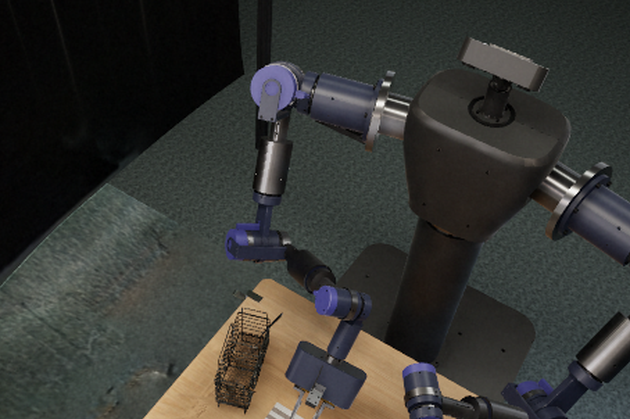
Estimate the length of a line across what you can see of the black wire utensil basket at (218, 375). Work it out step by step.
Physical size ≈ 10.6 cm
Opposite edges: (220, 353), (262, 366)
Size in the image = √((262 − 220)² + (366 − 353)²) = 44 px
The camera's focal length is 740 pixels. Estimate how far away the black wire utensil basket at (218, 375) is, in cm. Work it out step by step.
Depth = focal length × physical size / size in the image = 740 × 10.6 / 44 = 178.3 cm
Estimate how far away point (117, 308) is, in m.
2.658
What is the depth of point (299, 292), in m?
2.726
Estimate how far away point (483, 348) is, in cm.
212.7
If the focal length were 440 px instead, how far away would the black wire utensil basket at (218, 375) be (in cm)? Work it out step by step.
Depth = focal length × physical size / size in the image = 440 × 10.6 / 44 = 106.0 cm
